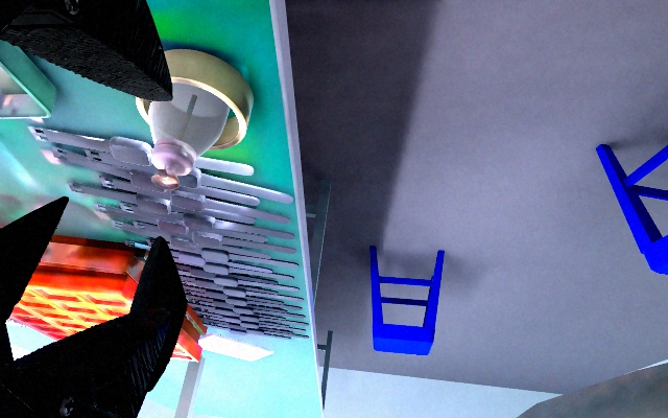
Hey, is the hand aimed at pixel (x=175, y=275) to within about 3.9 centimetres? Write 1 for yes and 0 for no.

0

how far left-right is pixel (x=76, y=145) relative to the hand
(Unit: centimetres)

26.0 centimetres to the left.

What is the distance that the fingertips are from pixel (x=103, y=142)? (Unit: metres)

0.373 metres.

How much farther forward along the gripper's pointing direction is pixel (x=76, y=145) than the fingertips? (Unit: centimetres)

29.8 centimetres.

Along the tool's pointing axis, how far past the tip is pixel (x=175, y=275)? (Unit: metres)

0.109 metres.

